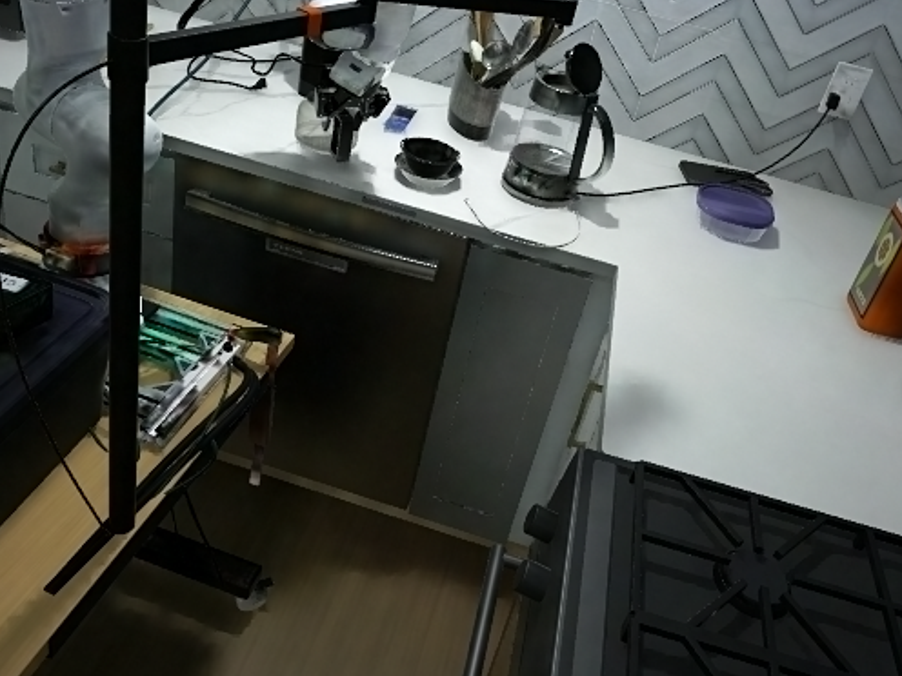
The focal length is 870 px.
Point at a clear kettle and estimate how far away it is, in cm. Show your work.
Position in the image: (559, 142)
Opposite edges: (547, 201), (592, 46)
Span in the image = √((592 - 547)² + (201 - 46)²) = 161 px
Physical span ≈ 30.4 cm
Distance = focal length × physical span / span in the image = 870 × 30.4 / 161 = 164.3 cm
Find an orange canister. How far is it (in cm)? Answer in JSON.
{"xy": [897, 291], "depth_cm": 149.8}
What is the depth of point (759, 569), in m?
1.01
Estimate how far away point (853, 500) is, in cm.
116.8
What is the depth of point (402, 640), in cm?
188.2
